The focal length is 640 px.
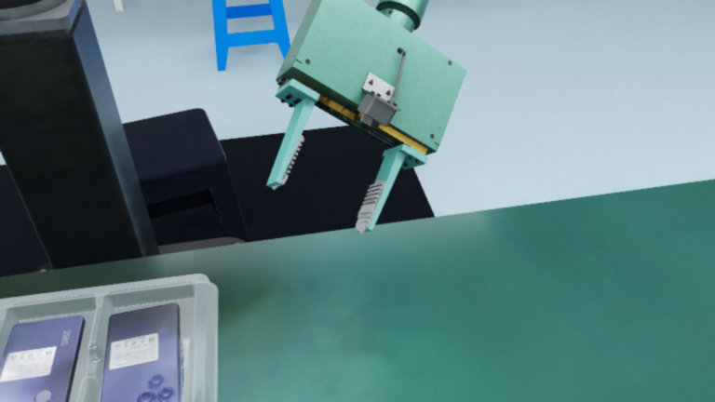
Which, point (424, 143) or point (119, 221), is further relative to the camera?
point (119, 221)

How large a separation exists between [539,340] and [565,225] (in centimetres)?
20.8

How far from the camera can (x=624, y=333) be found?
2.345 ft

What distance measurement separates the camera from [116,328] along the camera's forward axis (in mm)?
721

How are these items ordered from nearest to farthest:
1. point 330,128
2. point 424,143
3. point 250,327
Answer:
point 424,143
point 250,327
point 330,128

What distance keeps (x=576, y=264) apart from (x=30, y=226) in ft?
5.948

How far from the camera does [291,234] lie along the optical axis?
1989 millimetres

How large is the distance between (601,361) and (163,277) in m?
0.521

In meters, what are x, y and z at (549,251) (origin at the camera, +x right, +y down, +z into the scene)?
(0.246, 0.065, 0.821)

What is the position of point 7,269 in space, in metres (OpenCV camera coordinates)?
(-1.032, 0.202, 1.895)

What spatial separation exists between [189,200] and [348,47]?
1463 millimetres

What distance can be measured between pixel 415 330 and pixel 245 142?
70.36 inches

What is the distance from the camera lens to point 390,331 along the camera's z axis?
2.375 feet

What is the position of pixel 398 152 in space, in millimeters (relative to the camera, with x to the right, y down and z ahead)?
(36, -43, 565)

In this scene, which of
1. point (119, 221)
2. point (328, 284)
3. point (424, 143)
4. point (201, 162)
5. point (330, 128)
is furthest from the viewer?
point (330, 128)

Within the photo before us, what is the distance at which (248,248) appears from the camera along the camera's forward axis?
2.747 ft

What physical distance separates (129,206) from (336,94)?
57.5 cm

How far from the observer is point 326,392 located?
0.663 metres

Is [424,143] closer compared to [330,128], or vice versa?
[424,143]

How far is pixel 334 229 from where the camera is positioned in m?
2.006

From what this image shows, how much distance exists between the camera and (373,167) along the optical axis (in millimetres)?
2265

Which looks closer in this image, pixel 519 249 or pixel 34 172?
pixel 519 249

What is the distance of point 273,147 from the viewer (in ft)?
7.796
